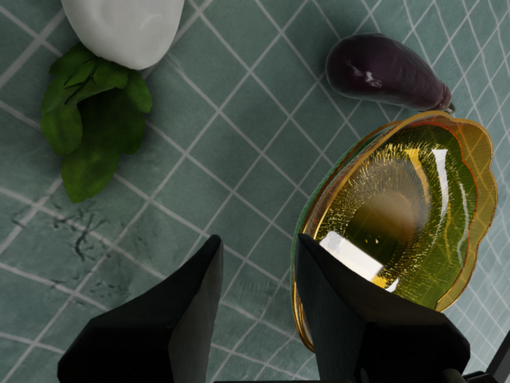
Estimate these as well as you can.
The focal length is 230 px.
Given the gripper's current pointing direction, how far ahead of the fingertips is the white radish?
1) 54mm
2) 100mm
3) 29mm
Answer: 3) 29mm
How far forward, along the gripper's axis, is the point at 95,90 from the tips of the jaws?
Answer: 16mm
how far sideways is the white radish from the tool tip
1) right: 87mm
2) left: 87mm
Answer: 2) left: 87mm
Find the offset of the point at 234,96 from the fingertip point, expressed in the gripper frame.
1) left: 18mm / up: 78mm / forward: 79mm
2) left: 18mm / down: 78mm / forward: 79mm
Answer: 1) left: 18mm / up: 78mm / forward: 79mm
